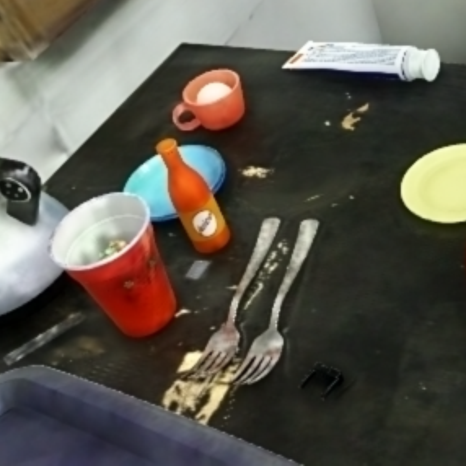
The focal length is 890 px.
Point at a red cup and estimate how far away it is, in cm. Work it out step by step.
Position in the image: (77, 232)
Opposite edges: (75, 208), (175, 308)
Size in pixels = sqrt((175 - 75)**2 + (308 - 208)**2) = 141 px
Physical size ~ 11.2 cm
Distance = focal length * physical size / size in pixels = 890 * 11.2 / 141 = 70.7 cm
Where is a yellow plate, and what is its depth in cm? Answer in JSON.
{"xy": [463, 196], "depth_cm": 73.1}
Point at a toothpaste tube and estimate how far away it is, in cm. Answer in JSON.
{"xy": [357, 57], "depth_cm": 88.9}
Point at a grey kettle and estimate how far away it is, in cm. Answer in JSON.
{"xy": [0, 222], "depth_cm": 73.0}
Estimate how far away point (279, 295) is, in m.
0.687
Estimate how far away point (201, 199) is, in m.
0.723
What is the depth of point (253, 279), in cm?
72.2
